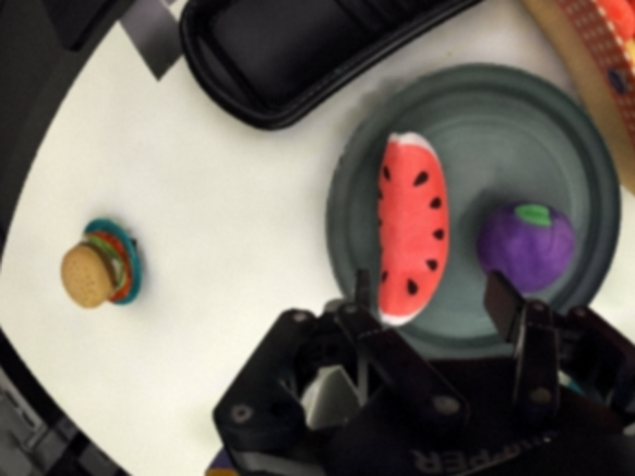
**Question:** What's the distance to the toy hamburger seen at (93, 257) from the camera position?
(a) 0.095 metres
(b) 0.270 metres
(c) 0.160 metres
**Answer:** b

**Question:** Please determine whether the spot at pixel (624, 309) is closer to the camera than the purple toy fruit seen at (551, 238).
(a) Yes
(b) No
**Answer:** b

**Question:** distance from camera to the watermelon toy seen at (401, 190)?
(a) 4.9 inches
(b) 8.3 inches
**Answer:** b

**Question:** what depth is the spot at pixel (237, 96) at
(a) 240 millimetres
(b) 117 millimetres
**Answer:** a

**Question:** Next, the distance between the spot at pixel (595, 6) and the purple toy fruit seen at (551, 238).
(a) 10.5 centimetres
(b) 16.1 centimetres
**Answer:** b

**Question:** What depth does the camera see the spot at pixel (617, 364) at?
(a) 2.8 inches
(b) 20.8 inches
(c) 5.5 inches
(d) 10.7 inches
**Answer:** a

